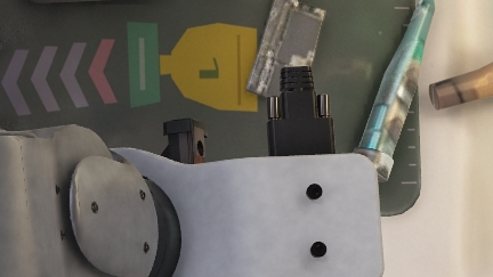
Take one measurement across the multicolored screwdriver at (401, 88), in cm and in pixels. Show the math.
Real span: about 1.5 cm
Opposite edges: (381, 82), (414, 93)
Span in the image = sqrt((414 - 381)^2 + (93 - 82)^2) = 35 px
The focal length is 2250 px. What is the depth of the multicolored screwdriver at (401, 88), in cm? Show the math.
Depth = focal length * real span / span in the image = 2250 * 1.5 / 35 = 96.4 cm
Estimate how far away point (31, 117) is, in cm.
95.3
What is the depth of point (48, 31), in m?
0.96
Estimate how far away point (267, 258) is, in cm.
76.5
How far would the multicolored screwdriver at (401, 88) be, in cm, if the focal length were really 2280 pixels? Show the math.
Depth = focal length * real span / span in the image = 2280 * 1.5 / 35 = 97.7 cm
